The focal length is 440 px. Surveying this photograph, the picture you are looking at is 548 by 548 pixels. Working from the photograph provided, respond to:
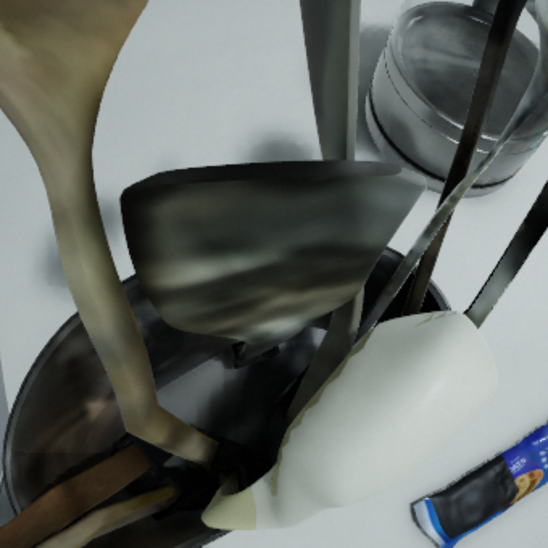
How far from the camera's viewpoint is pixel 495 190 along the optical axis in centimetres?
33.9

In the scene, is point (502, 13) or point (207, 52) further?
point (207, 52)

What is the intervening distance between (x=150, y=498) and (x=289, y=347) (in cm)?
14.1

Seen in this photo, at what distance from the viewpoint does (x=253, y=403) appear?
29.3 centimetres

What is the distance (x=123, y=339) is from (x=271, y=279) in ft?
0.18

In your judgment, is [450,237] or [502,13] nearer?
[502,13]

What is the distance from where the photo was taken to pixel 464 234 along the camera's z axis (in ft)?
1.09

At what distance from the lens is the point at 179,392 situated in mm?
293

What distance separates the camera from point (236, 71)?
0.38 meters

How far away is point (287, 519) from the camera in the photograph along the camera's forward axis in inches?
5.18

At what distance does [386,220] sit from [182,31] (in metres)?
0.38

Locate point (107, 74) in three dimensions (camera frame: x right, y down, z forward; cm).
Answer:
(-4.2, -5.0, 9.7)

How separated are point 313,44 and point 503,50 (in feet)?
0.23

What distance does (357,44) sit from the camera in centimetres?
9.4

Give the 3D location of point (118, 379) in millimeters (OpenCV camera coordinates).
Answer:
(-59, 40, 154)

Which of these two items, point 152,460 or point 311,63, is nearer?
point 311,63

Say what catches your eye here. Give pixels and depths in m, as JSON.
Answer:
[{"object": "grey turner", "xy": [242, 286], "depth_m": 0.141}, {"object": "white rice paddle", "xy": [413, 386], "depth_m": 0.104}]

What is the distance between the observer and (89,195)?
4.30 inches
